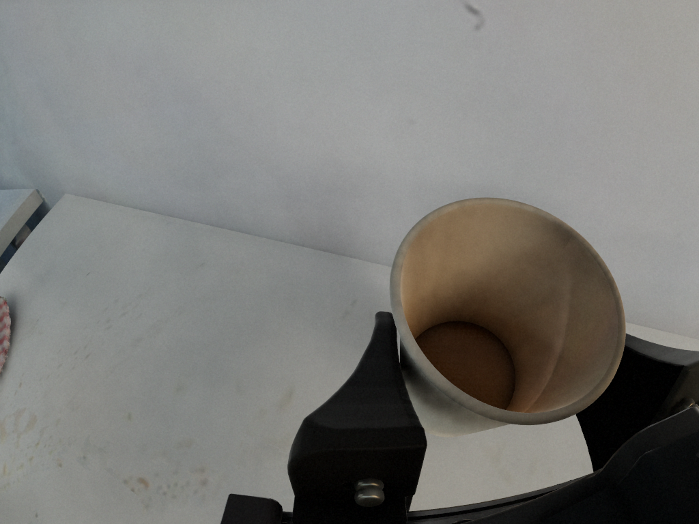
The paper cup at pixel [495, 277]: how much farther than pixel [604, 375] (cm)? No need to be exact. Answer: 6 centimetres
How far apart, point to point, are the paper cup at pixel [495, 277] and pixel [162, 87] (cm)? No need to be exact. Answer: 24 centimetres
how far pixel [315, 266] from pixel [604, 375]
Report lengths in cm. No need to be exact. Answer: 23 centimetres
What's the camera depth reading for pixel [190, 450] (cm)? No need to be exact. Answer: 18 centimetres
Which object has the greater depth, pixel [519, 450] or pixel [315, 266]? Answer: pixel [315, 266]
